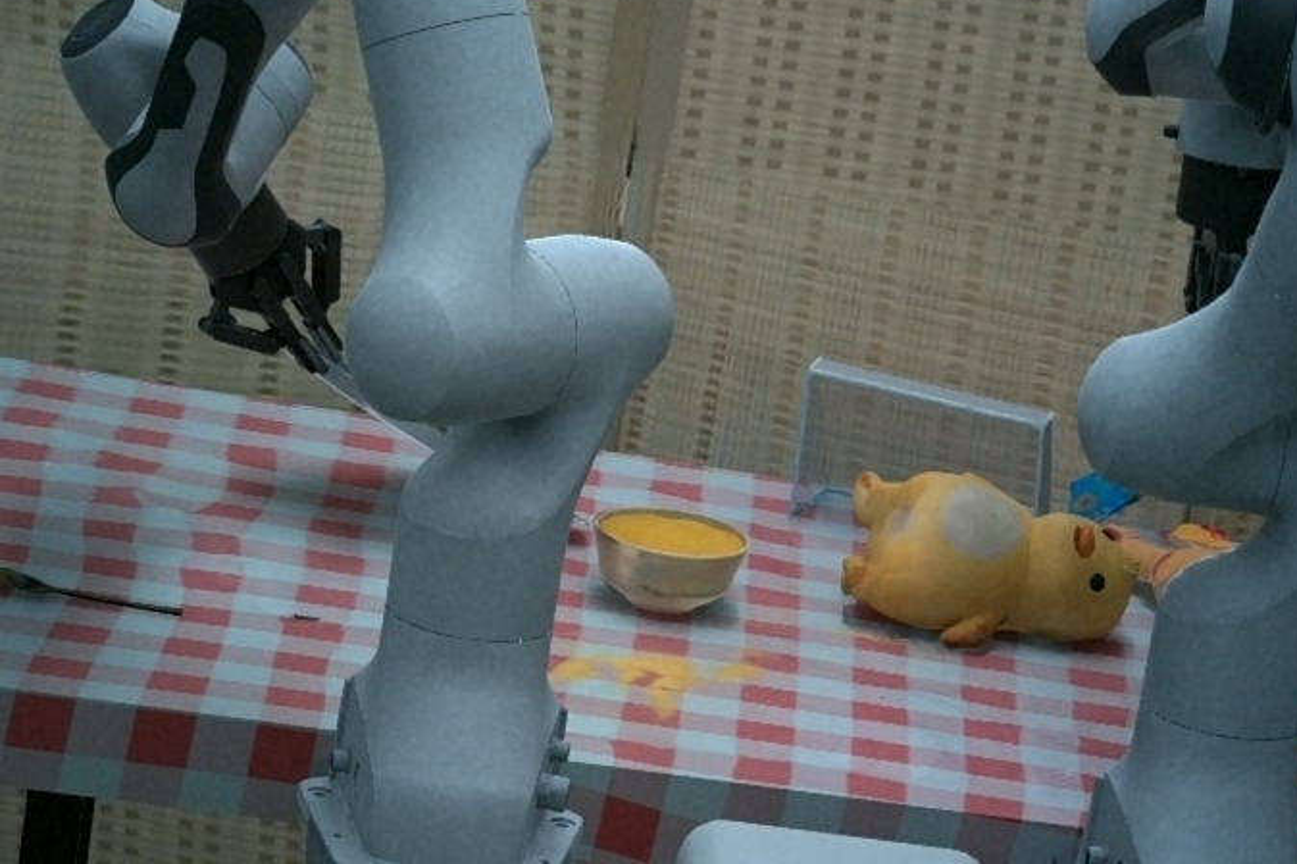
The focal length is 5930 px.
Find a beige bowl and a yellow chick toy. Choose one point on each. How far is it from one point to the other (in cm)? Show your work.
Beige bowl: pixel (699, 576), depth ≈ 435.4 cm
Yellow chick toy: pixel (968, 582), depth ≈ 440.0 cm
Difference in the image plane ≈ 20.0 cm
Depth difference = 440.0 - 435.4 = 4.6 cm
Distance = √(difference in the image plane² + depth difference²) = √(20.0² + 4.6²) = 20.5 cm
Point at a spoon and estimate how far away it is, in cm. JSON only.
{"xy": [6, 576], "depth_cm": 421.2}
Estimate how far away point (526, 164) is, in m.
3.752
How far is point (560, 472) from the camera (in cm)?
379.6
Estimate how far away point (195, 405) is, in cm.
472.8
